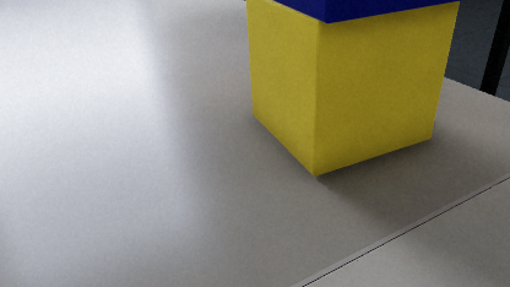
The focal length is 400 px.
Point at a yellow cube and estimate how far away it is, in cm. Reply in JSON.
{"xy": [345, 66], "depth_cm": 13.6}
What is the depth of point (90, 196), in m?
0.151
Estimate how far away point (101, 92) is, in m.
0.235
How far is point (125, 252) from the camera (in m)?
0.126
